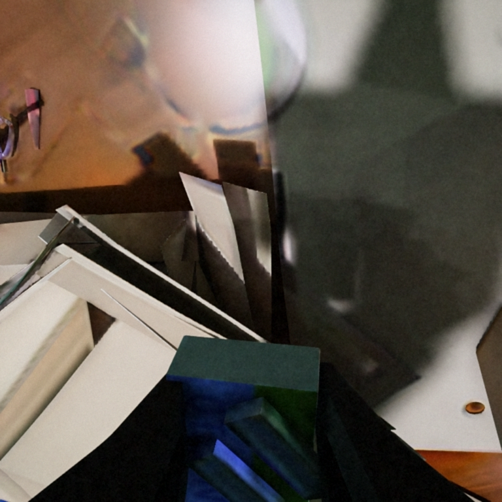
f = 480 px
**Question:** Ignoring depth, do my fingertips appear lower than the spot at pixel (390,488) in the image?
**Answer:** no

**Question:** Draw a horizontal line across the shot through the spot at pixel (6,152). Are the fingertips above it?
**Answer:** no

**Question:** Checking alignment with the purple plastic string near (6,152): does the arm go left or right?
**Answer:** left

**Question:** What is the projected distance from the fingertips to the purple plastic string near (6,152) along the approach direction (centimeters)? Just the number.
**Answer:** 16.3

